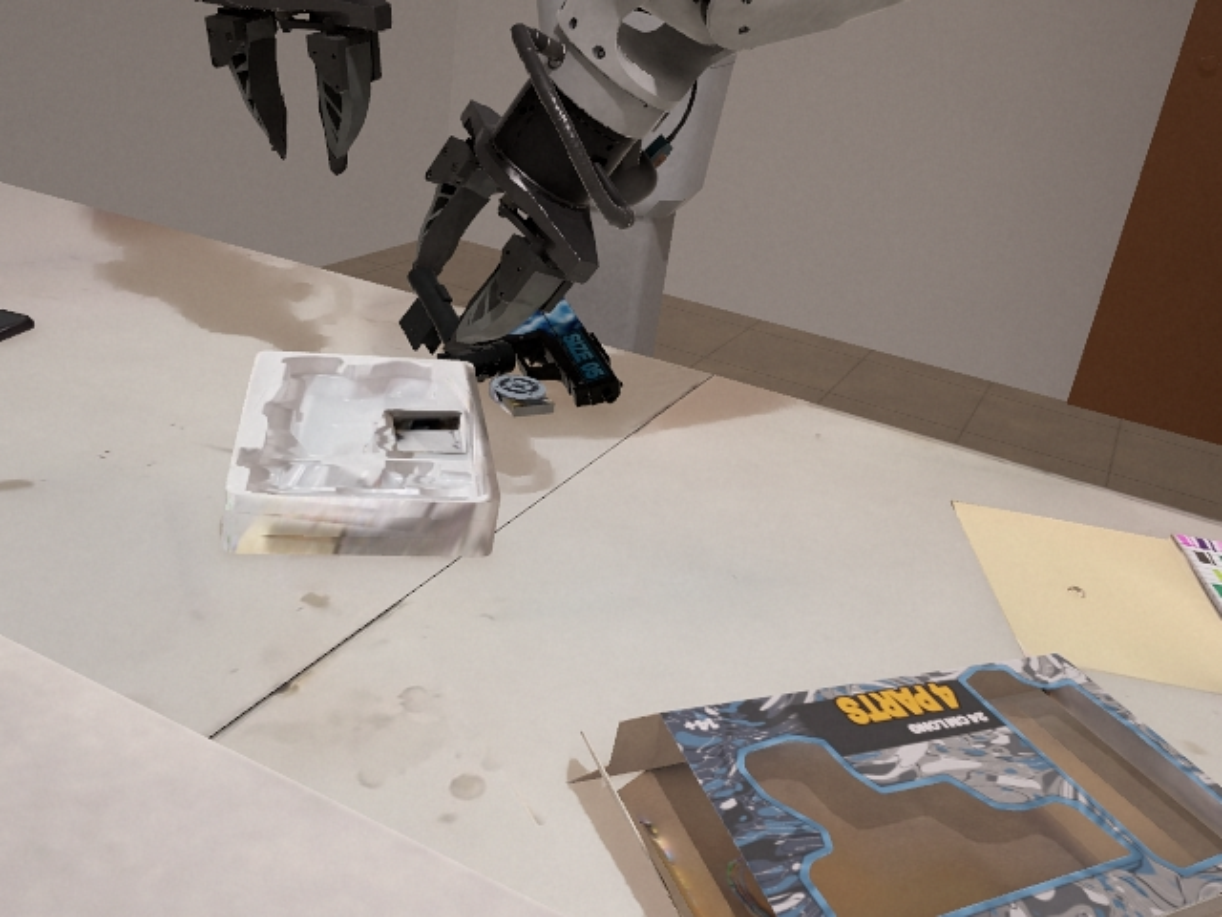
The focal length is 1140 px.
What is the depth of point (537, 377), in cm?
92.5
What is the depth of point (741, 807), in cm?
46.0
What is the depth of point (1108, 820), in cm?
49.0
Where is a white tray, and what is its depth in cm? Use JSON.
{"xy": [294, 451], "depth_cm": 71.5}
